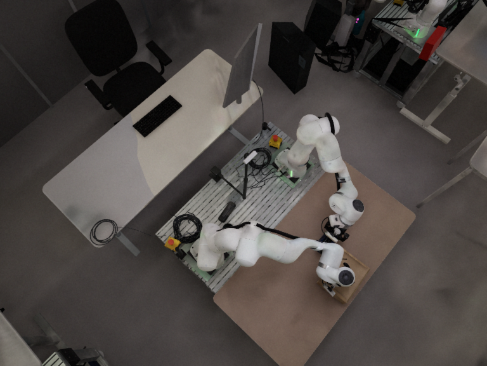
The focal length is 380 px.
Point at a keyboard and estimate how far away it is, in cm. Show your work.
Position in the image: (161, 113)
Opposite edges: (138, 131), (176, 100)
Size in the image = sqrt((176 - 138)^2 + (131 - 100)^2) = 49 px
Real size: about 35.8 cm
Depth = focal length * real size / size in the image = 380 * 35.8 / 49 = 277.6 cm
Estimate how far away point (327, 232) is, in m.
2.011
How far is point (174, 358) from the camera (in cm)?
281.6
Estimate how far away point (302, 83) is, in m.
3.600
